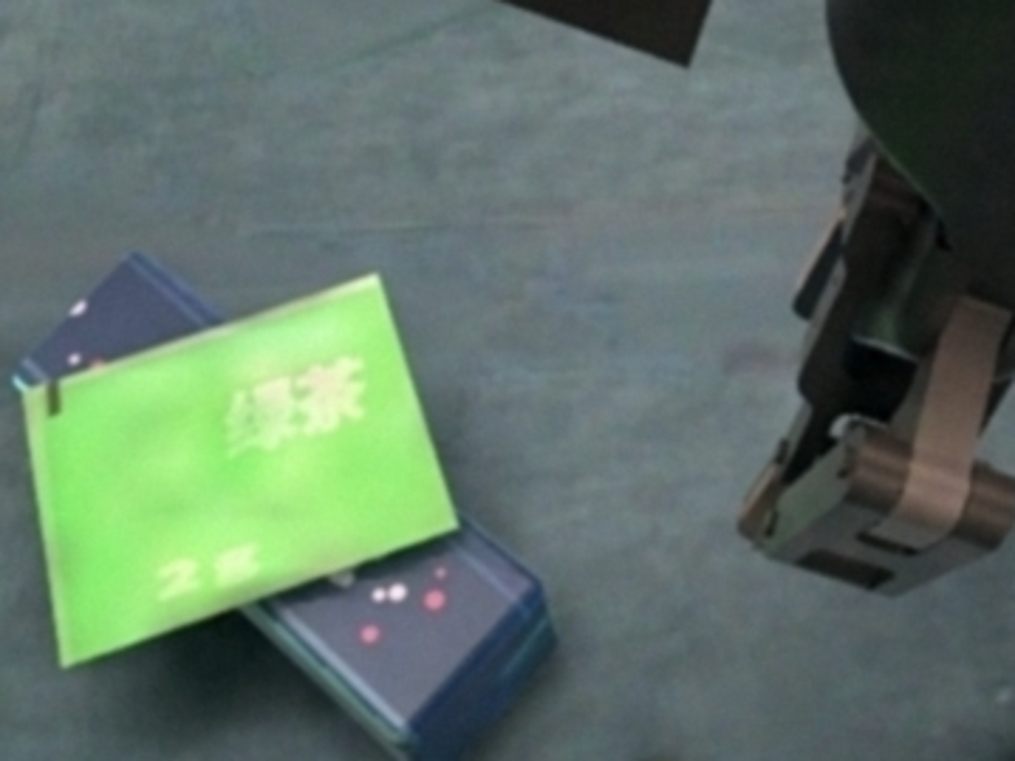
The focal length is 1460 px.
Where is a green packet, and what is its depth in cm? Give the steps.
Pixel: (213, 521)
Endpoints: (42, 528), (418, 405)
Apparent span = √((418 − 42)² + (528 − 405)²) = 396 px
Actual span ≈ 9.7 cm
Distance from the camera = focal length × actual span ÷ apparent span = 1460 × 9.7 ÷ 396 = 35.8 cm
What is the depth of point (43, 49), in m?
0.508
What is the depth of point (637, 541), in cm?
40.3
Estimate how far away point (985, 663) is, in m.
0.381
